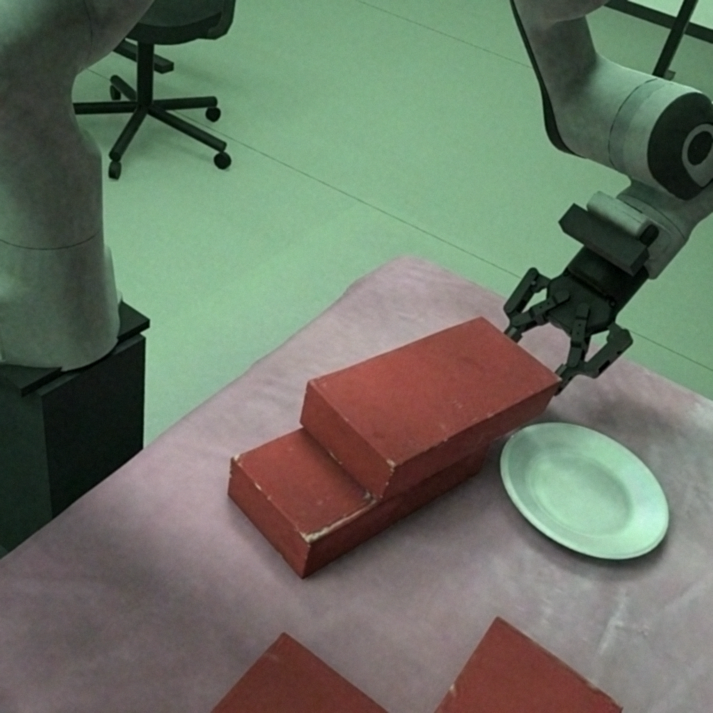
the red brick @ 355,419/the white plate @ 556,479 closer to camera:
red brick
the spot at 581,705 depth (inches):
23.2
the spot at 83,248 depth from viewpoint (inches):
30.1
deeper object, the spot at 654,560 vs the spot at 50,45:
spot at 654,560
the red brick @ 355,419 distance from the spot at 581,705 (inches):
11.2
